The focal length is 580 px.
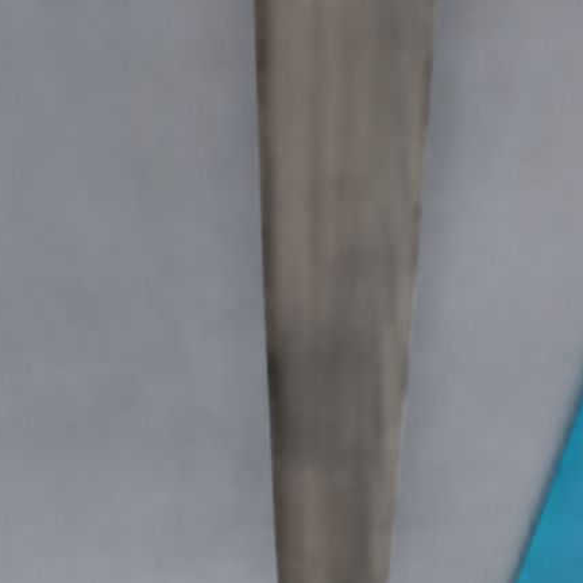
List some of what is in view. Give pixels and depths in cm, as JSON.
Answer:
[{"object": "wooden stick", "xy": [352, 138], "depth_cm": 4.8}]

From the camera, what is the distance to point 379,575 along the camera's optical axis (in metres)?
0.07

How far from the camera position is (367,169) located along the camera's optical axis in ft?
0.16

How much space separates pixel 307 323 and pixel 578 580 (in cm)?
11.8

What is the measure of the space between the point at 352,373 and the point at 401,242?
14 millimetres

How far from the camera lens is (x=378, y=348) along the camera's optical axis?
0.06 m

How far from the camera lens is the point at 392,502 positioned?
0.06 metres

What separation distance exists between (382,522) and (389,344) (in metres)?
0.02

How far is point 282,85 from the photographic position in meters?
0.05

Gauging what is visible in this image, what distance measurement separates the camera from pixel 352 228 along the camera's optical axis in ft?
0.17

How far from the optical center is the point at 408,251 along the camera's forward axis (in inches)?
2.05

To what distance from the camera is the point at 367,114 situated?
4.7 cm

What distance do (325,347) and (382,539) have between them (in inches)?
1.06

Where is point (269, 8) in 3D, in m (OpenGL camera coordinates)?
(-0.002, 0.021, -0.045)

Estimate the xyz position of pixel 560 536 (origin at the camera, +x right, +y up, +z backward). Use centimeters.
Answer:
(6.0, -5.5, -12.2)
